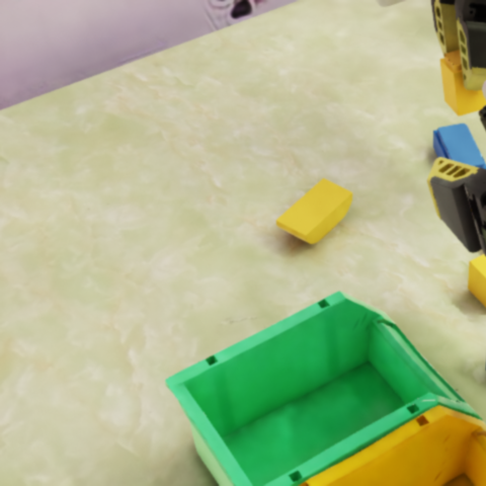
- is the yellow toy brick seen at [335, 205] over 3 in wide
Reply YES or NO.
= NO.
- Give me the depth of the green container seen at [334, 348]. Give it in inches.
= 33.2
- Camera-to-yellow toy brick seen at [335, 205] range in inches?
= 38.1
